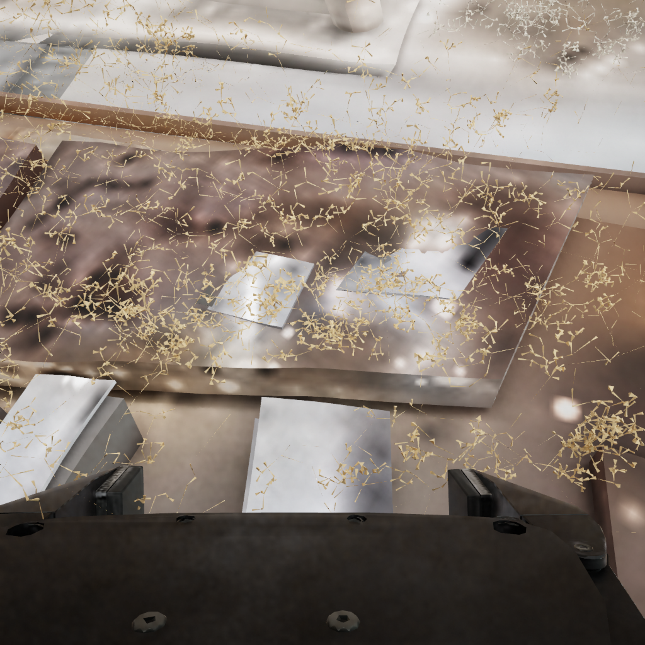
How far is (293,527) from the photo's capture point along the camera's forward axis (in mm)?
71

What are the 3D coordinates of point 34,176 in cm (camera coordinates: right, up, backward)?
(-18.0, 9.1, -35.4)

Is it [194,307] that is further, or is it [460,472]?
[194,307]

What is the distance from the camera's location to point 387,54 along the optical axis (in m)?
0.465

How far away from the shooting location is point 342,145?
32.4cm

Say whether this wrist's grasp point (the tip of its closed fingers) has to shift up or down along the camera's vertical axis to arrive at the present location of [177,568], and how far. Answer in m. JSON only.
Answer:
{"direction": "up", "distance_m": 0.026}

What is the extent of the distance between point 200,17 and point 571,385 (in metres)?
0.445

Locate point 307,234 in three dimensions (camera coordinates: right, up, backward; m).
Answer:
(-0.008, 0.045, -0.289)

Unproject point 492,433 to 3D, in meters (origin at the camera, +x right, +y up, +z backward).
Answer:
(0.075, -0.049, -0.249)

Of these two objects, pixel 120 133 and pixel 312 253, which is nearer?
pixel 312 253

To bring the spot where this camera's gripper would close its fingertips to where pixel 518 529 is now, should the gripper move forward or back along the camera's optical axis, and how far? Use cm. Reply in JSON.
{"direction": "back", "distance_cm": 9.9}

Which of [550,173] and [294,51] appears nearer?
[550,173]

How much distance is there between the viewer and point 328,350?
0.812 feet

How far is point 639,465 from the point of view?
0.224 metres

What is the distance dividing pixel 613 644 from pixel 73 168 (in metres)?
0.337

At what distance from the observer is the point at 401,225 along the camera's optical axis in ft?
0.957

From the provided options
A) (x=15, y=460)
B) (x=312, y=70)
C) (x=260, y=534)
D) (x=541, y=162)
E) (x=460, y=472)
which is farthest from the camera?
(x=312, y=70)

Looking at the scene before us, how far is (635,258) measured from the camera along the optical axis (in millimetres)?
306

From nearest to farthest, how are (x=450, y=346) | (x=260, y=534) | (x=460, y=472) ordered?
(x=260, y=534), (x=460, y=472), (x=450, y=346)

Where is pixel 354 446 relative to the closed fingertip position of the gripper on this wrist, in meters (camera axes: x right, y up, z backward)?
(0.019, 0.005, -0.043)

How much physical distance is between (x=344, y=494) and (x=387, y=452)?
0.074ft

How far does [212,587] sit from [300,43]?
49.3 centimetres

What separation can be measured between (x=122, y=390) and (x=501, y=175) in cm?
22.9

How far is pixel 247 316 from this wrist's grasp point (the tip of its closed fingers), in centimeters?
10.7

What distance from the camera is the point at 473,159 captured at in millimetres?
366

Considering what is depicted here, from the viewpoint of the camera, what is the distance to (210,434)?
254 mm

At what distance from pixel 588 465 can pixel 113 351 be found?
0.211 m
